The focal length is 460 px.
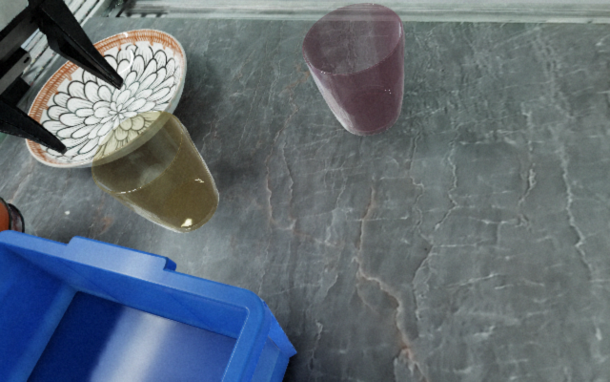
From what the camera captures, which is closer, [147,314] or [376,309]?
[376,309]

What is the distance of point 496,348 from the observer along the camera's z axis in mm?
306

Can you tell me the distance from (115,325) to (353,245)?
21.0cm

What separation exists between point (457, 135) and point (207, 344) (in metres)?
0.27

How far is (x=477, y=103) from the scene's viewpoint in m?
0.41

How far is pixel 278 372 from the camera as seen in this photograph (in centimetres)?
32.6

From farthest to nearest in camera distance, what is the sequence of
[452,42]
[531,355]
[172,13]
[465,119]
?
[172,13]
[452,42]
[465,119]
[531,355]

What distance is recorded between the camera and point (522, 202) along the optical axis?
0.35 metres

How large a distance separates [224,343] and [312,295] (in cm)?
7.6

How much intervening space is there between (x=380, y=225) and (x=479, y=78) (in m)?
0.17

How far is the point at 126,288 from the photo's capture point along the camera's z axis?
13.10 inches

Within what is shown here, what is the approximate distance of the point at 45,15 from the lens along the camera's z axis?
13.88 inches

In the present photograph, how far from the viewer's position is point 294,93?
19.21 inches

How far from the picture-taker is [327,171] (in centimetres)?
42.2

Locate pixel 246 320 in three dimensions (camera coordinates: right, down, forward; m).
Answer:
(-0.033, 0.073, 0.259)

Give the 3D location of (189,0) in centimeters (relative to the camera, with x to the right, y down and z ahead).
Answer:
(-17.9, -29.5, 71.4)

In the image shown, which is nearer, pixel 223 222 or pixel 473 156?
pixel 473 156
